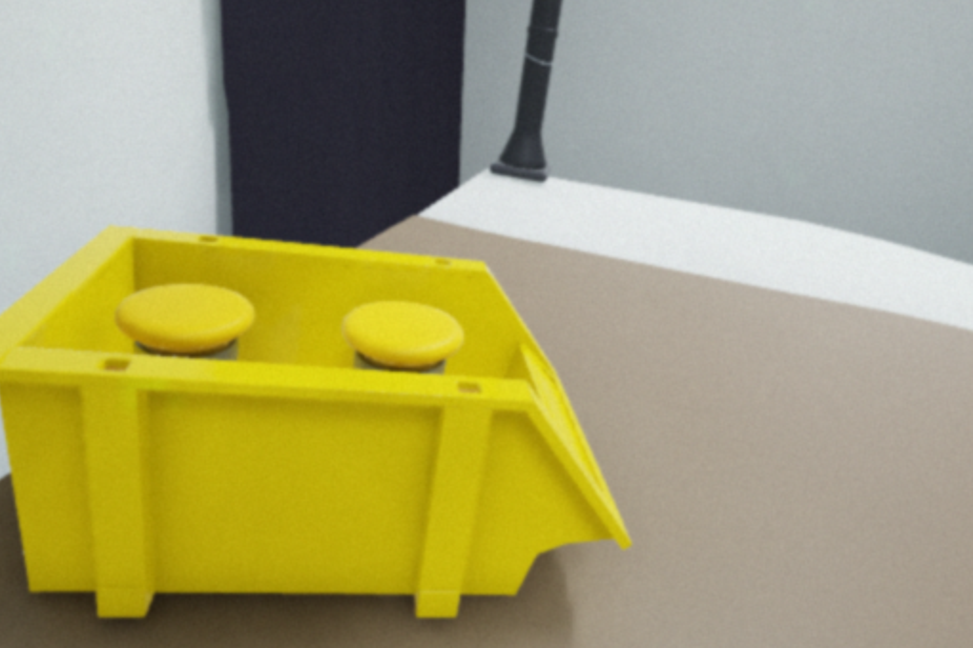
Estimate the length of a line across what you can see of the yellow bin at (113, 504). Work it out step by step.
Real span ≈ 16.9 cm
Edges: (1, 421), (577, 421)
Apparent span = 577 − 1 = 576 px
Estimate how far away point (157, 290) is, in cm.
22.6
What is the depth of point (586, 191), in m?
0.849
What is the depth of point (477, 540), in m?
0.216
